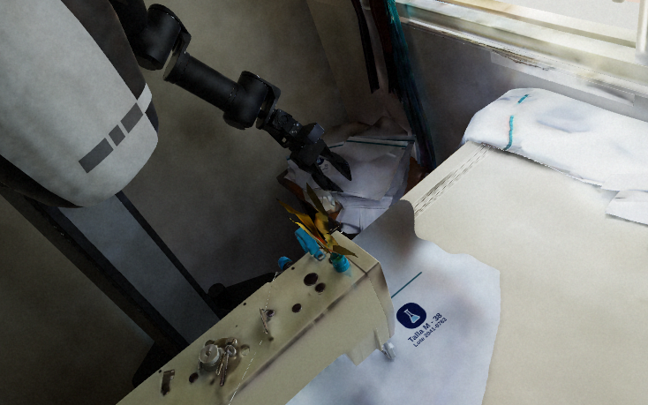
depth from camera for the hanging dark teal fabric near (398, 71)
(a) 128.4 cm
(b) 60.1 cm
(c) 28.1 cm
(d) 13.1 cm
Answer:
a
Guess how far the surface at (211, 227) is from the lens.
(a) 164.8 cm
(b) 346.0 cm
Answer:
a
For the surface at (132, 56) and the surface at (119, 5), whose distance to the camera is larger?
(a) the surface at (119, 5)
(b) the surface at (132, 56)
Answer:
a
